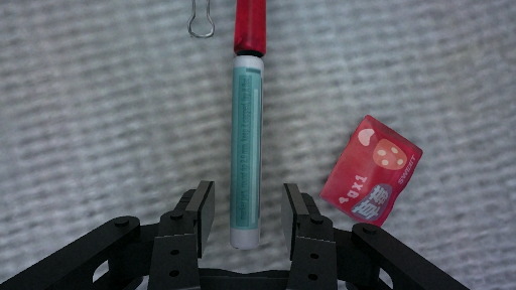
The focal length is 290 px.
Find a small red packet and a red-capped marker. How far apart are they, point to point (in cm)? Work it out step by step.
Small red packet: at (379, 158), depth ≈ 16.1 cm
Red-capped marker: at (251, 88), depth ≈ 15.2 cm
Gap in the image plane ≈ 7.9 cm
Depth gap = 16.1 − 15.2 = 0.9 cm
Total distance = √(gap in the image plane² + depth gap²) = √(7.9² + 0.9²) = 8.0 cm
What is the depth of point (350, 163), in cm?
16.4
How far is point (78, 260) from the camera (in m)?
0.085
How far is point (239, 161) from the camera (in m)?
0.152
